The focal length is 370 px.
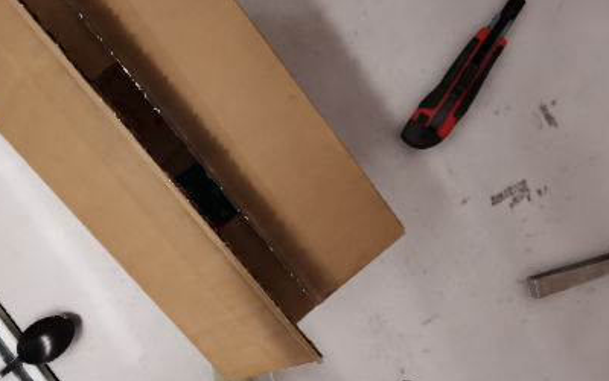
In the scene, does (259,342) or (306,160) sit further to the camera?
(306,160)

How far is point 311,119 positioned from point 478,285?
1.055 feet

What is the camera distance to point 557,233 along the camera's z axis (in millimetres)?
450

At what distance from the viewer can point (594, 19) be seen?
0.452 metres

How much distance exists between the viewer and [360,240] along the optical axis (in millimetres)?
209

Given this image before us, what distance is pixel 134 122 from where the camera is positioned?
9.50 inches

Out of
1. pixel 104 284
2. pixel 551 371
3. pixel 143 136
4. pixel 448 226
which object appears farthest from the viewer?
pixel 551 371

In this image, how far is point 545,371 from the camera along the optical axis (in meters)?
0.454

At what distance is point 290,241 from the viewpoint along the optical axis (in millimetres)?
199

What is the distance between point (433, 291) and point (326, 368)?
0.137 meters

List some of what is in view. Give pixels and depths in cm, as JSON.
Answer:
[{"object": "brown cardboard box", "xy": [5, 14], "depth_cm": 12.6}, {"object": "long black spoon", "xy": [40, 340], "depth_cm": 29.8}]

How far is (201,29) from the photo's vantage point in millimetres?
181

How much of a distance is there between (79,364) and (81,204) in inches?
9.50

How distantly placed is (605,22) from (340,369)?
18.21 inches

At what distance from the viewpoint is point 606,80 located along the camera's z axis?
0.459m

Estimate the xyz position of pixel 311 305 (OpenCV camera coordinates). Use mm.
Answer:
(2, 64, 205)

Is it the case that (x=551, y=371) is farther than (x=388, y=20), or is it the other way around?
(x=551, y=371)

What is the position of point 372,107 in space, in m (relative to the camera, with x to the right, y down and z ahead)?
(0.062, -0.081, 0.385)
